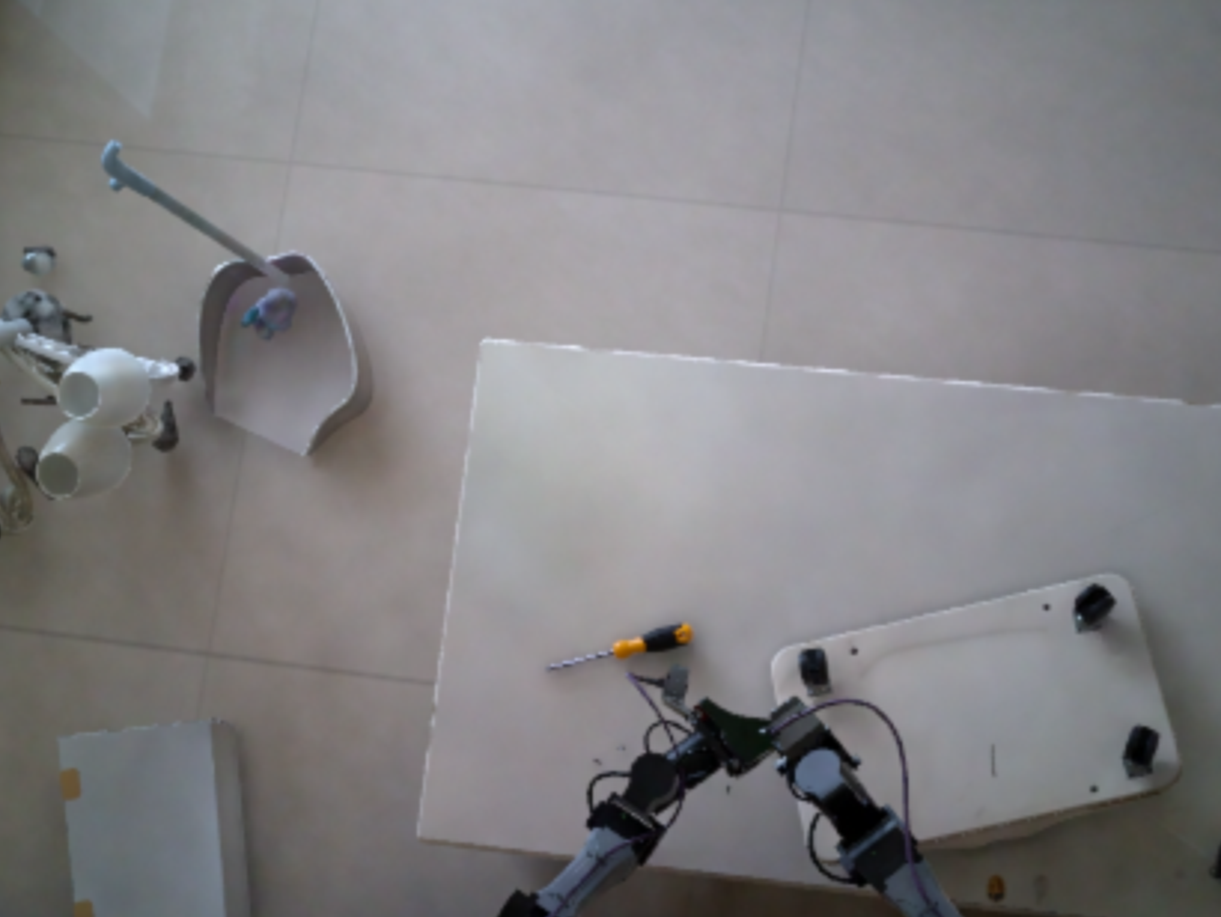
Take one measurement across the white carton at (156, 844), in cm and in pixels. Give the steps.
Real size ≈ 25.9 cm
Opposite edges: (69, 854), (243, 836)
Size in pixels = √((243 − 69)² + (854 − 836)²) = 175 px
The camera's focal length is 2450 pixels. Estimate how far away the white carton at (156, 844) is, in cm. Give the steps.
Distance = focal length × real size ÷ size in pixels = 2450 × 25.9 ÷ 175 = 362.6 cm
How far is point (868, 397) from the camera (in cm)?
332.7
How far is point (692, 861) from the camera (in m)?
3.243
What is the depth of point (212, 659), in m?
3.829
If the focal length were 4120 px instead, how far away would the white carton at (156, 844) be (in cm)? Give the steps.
Distance = focal length × real size ÷ size in pixels = 4120 × 25.9 ÷ 175 = 609.8 cm
